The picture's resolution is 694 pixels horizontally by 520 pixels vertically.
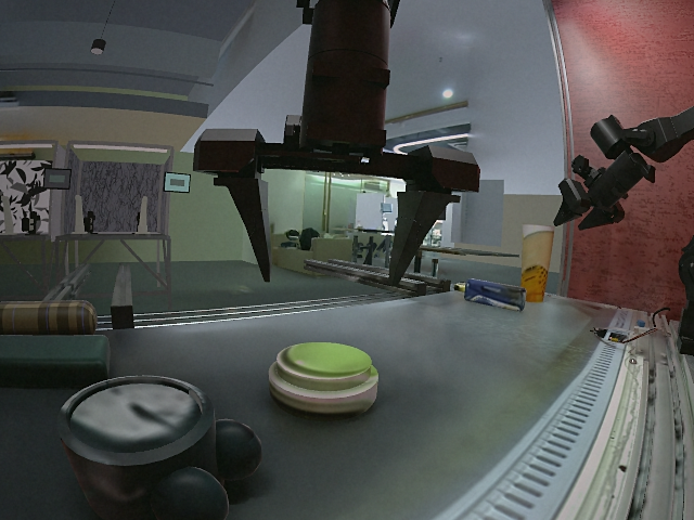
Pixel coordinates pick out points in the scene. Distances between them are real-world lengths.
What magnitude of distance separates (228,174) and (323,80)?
83 mm

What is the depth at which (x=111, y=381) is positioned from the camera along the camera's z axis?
0.421 ft

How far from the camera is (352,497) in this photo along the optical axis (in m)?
0.130

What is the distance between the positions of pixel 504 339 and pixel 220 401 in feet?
1.134

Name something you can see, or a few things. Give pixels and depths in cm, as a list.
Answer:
- round tin [318,377]: 20.4 cm
- blue stapler [485,288]: 58.4 cm
- dark teal cylinder [116,437]: 9.3 cm
- tall cup [538,233]: 60.0 cm

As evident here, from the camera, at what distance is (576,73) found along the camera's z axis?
0.620 metres

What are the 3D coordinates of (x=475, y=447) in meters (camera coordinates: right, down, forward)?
(0.081, 0.118, 0.169)

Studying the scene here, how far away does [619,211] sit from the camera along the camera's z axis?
47.0cm

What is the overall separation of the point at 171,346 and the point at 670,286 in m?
0.942

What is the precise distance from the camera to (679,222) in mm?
454

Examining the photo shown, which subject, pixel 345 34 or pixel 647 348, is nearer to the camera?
pixel 345 34

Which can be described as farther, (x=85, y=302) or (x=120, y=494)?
(x=85, y=302)

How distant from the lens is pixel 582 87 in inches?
24.17

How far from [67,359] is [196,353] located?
5.22 inches

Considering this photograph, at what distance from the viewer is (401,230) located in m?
0.226

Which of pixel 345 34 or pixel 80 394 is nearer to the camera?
pixel 80 394

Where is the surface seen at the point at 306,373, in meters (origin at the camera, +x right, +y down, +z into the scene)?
(-0.027, 0.076, 0.209)

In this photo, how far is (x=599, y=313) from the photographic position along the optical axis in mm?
514
